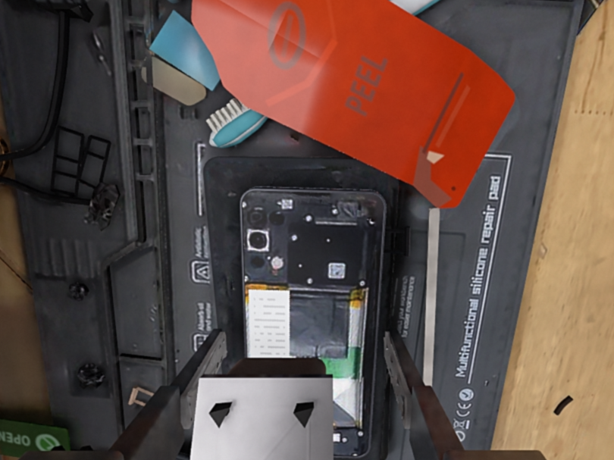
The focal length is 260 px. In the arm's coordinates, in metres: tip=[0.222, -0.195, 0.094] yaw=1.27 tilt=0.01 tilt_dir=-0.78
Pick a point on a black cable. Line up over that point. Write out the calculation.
Black cable: pixel (67, 200)
Where the gripper would land: (306, 334)
Gap right in the image ≈ -0.138 m
Gap up in the image ≈ 0.073 m
Image right, in the arm's axes = (cos(yaw), sin(yaw)) = (cos(1.27), sin(1.27)) = (0.296, 0.955)
Image up, in the arm's axes = (-sin(yaw), cos(yaw)) = (-0.955, 0.296)
Move = gap right · image right + gap up · image up = -0.138 · (0.296, 0.955) + 0.073 · (-0.955, 0.296) = (-0.111, -0.110) m
Goal = tip + move = (0.222, -0.195) + (-0.111, -0.110) = (0.111, -0.305) m
Length of the move = √((-0.111)² + (-0.110)²) = 0.156 m
Already lined up (within 0.02 m)? 0.156 ≥ 0.02, so no
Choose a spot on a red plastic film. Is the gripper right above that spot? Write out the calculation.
Red plastic film: pixel (310, 11)
Where the gripper would land: (306, 334)
Gap right in the image ≈ 0.004 m
Gap up in the image ≈ 0.168 m
Image right, in the arm's axes = (cos(yaw), sin(yaw)) = (cos(1.27), sin(1.27)) = (0.296, 0.955)
Image up, in the arm's axes = (-sin(yaw), cos(yaw)) = (-0.955, 0.296)
Move = gap right · image right + gap up · image up = 0.004 · (0.296, 0.955) + 0.168 · (-0.955, 0.296) = (-0.159, 0.054) m
Goal = tip + move = (0.222, -0.195) + (-0.159, 0.054) = (0.063, -0.141) m
Length of the move = √((-0.159)² + 0.054²) = 0.168 m
Lined up (within 0.02 m)? 0.168 ≥ 0.02, so no
